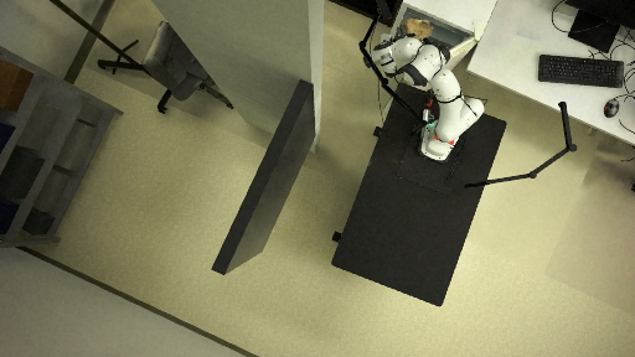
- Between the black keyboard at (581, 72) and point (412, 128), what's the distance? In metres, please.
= 1.05
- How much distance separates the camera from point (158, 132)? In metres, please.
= 3.47
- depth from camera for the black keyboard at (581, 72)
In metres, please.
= 2.73
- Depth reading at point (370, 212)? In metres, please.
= 2.58
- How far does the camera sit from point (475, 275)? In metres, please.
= 3.38
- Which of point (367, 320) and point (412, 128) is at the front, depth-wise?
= point (412, 128)
